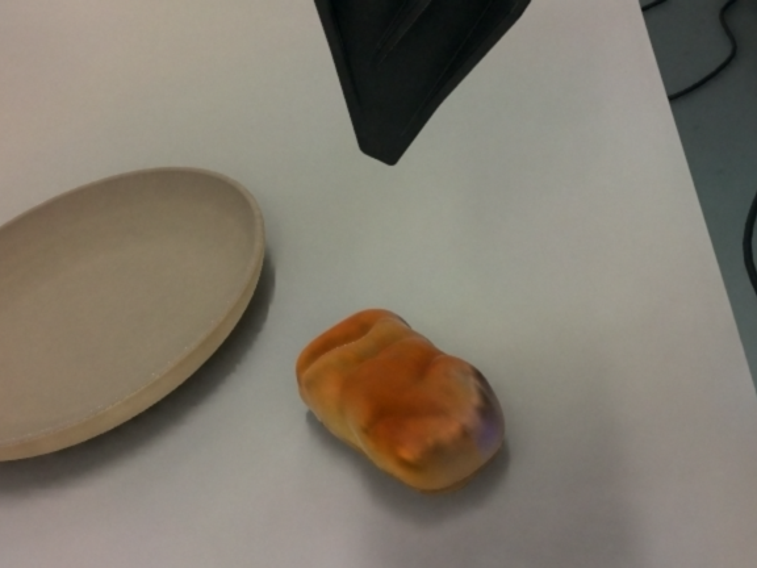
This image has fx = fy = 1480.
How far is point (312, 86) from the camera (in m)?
0.934
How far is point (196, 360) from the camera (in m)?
0.714
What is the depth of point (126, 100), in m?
1.014
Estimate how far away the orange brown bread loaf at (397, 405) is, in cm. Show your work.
Real span ≈ 5.5 cm
Endpoints: (362, 454), (438, 349)
Span in pixels = √((438 - 362)² + (454 - 349)²) = 130 px
Distance = focal length × real span / span in pixels = 1480 × 5.5 / 130 = 62.6 cm
